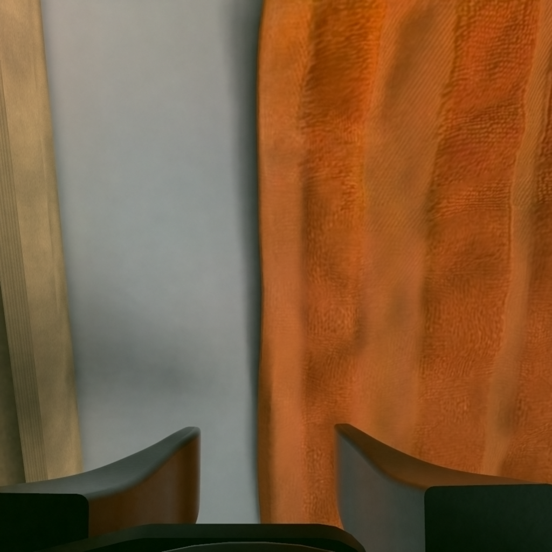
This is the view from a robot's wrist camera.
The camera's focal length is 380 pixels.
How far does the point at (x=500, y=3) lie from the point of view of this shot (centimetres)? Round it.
12

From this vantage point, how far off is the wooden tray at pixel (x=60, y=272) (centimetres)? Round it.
14

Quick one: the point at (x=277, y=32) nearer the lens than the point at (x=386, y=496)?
no

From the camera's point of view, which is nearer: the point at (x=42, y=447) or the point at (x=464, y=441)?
point at (x=42, y=447)

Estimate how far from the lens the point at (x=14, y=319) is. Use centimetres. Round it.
13

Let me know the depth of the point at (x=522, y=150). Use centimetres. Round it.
14

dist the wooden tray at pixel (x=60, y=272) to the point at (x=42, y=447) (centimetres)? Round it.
6

